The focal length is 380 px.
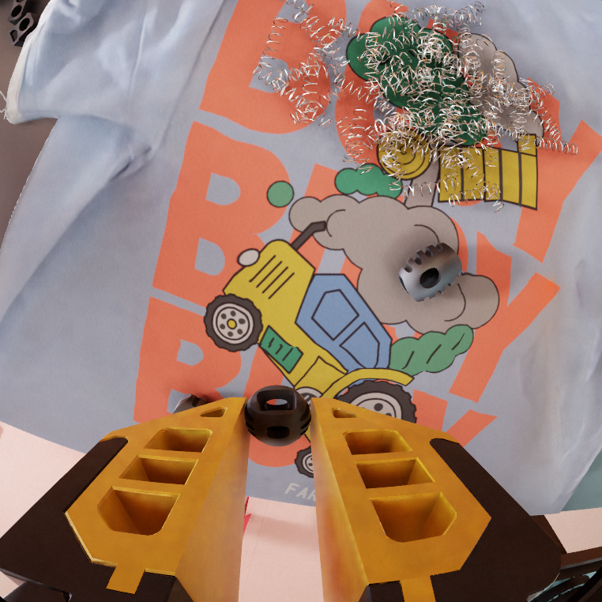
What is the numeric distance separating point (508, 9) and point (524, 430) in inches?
7.01

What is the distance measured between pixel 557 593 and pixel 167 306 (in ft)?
1.068

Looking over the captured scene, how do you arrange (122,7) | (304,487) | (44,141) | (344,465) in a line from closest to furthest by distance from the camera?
(344,465) < (122,7) < (44,141) < (304,487)

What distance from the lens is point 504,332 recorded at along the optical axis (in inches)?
5.28

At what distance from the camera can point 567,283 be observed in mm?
129

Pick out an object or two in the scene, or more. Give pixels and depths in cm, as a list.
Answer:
- dark grey housing (298, 416): 8.4 cm

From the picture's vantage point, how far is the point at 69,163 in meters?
0.113

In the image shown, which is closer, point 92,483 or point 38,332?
point 92,483

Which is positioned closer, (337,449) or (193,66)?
(337,449)

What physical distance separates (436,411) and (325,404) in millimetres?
80

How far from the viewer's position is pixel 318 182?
0.391ft

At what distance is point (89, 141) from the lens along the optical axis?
0.364 feet

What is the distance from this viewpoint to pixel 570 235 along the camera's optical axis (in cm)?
12.3

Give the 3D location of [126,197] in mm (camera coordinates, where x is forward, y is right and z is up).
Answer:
(116, -59, 36)

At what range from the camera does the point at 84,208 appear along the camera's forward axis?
0.113 meters

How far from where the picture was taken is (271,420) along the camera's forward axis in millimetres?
83

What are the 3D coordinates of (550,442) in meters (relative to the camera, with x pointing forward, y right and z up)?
(0.147, 0.121, -0.067)

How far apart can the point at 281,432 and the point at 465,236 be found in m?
0.091
